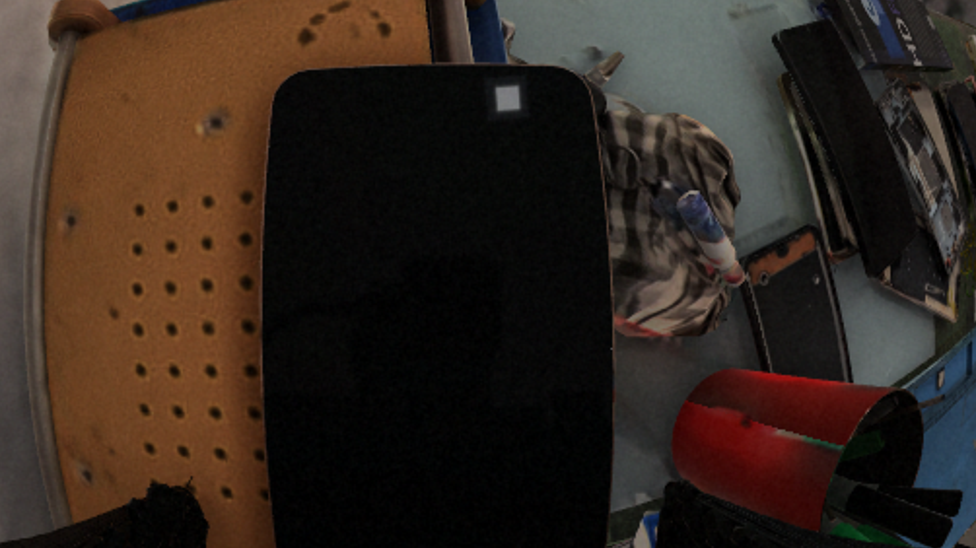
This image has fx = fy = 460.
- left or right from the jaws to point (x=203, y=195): left
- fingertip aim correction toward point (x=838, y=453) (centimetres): right: 12.8 / down: 1.9
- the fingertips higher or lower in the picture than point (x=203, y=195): lower
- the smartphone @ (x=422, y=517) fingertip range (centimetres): 1.0
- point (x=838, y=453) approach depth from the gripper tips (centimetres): 1.5
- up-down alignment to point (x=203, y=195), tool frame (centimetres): up: 5.8
